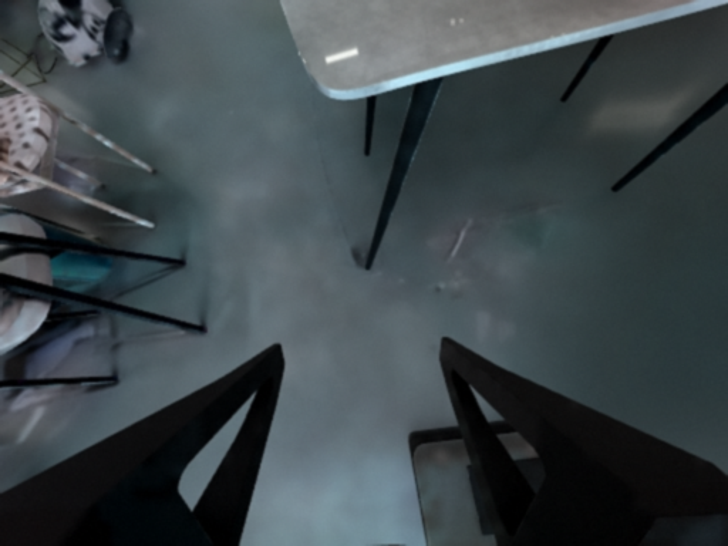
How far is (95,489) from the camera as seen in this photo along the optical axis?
1.50 inches

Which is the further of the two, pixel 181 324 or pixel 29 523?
pixel 181 324

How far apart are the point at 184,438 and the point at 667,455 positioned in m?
0.10

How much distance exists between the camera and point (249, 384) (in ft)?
0.26

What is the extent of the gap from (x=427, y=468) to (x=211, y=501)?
2.483 ft

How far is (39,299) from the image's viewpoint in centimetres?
56.8

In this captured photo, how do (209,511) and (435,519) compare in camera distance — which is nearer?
(209,511)

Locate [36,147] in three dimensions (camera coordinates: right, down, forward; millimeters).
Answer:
(-1132, -434, 791)

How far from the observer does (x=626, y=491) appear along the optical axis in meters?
0.04

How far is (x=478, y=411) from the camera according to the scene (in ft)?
0.29

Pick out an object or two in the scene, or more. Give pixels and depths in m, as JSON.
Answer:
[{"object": "chair", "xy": [40, 134], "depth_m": 0.803}]

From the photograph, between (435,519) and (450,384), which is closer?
(450,384)

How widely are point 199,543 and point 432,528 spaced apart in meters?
0.84

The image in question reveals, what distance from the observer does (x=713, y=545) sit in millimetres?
37

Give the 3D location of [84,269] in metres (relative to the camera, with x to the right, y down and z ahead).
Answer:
(-1.282, -0.016, 1.051)

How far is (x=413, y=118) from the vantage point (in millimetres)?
424

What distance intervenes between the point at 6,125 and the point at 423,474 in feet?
5.88

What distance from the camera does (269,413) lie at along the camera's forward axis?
0.310 feet
